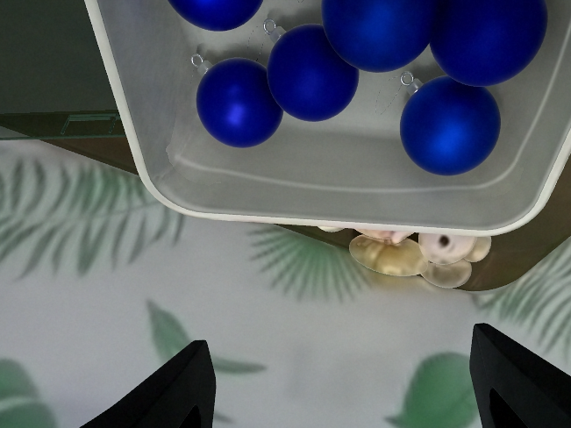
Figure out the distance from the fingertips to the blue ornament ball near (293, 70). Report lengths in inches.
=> 6.9 in
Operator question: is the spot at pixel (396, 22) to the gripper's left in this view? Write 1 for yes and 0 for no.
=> 0
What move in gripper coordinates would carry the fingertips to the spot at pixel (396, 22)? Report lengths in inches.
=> 1.2 in to the right; 2.1 in up; 5.9 in forward
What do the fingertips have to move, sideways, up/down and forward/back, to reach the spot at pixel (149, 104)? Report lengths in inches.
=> 3.7 in to the left; 0.5 in up; 7.0 in forward
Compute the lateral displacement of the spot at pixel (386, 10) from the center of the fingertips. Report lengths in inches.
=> 1.0 in to the right
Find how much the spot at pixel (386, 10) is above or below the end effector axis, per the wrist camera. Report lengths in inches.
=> 2.3 in up
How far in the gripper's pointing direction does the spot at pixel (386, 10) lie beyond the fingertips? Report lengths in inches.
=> 5.9 in
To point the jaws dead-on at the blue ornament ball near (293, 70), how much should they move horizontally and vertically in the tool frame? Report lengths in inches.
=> 0.7 in to the left; 1.2 in up
